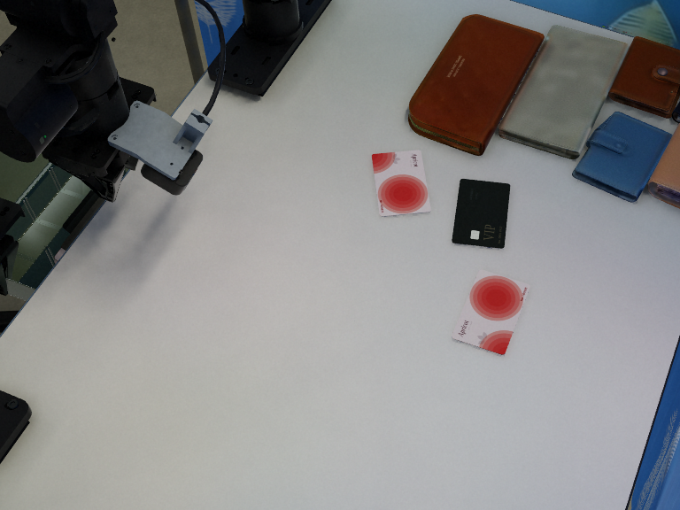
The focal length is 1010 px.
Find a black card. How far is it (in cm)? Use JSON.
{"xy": [486, 220], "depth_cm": 105.3}
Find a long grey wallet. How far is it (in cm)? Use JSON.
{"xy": [552, 79], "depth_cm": 116.2}
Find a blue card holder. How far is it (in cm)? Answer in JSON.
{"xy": [615, 142], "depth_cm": 110.8}
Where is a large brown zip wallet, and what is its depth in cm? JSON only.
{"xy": [455, 110], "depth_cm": 111.8}
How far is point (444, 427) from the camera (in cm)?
91.8
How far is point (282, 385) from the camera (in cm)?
93.7
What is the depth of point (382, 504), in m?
0.874
